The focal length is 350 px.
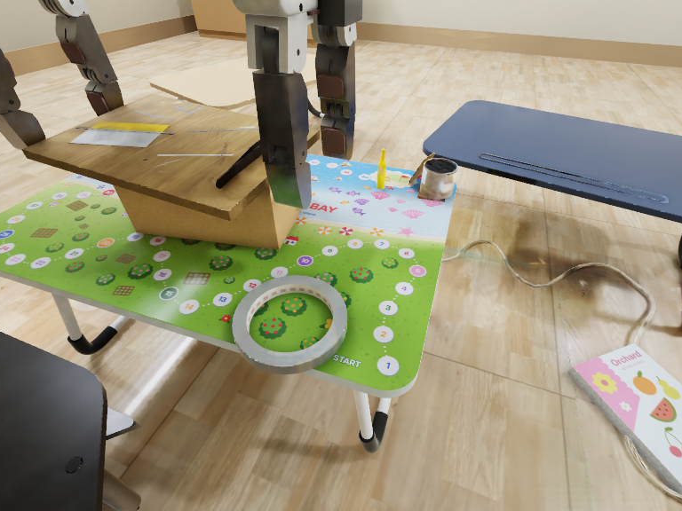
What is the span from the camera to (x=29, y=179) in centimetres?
116.4

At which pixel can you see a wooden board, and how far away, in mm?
[108,163], 388 mm

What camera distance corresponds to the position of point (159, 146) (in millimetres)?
417

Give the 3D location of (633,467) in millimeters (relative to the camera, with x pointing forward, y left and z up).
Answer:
(518, -441, -319)

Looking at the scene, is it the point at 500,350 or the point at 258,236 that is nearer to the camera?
the point at 258,236

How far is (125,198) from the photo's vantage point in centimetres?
44.0

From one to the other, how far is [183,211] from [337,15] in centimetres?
28.5

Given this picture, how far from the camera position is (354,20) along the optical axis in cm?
29.3

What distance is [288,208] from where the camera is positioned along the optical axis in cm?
46.0

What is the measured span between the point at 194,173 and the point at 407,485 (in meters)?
0.51

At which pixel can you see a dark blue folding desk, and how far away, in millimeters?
[569, 161], 691 millimeters

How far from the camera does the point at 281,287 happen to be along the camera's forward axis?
1.267 feet

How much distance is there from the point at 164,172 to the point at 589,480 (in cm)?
70.5

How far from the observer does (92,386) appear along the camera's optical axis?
13.98 inches

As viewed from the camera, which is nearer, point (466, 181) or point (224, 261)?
point (224, 261)

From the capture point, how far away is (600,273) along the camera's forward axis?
0.83 m

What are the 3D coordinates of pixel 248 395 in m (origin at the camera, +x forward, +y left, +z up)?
(0.608, 0.161, -0.241)

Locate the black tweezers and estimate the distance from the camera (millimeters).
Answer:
[248, 158], 383 millimeters

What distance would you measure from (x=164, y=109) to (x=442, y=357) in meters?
0.62

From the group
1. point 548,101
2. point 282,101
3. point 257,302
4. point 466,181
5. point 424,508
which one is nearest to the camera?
point 282,101
